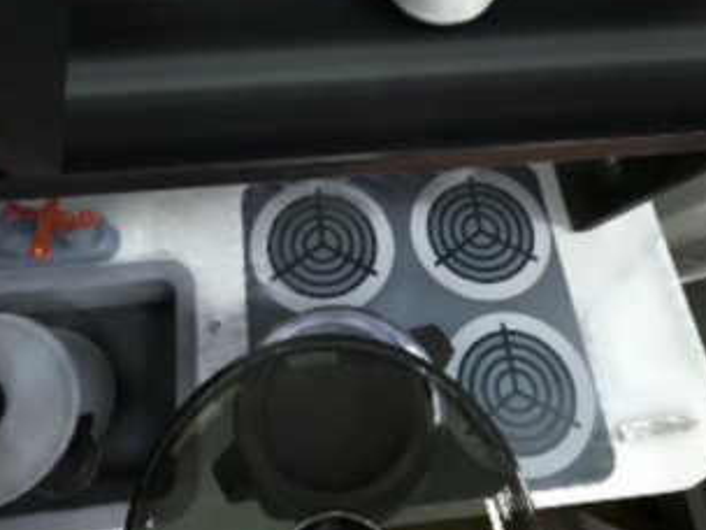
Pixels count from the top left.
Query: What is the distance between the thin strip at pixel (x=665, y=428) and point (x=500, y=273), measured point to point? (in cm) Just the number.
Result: 15.6
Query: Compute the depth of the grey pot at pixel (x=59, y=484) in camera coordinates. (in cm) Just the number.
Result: 23.2
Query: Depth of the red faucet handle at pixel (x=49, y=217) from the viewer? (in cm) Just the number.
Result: 22.8
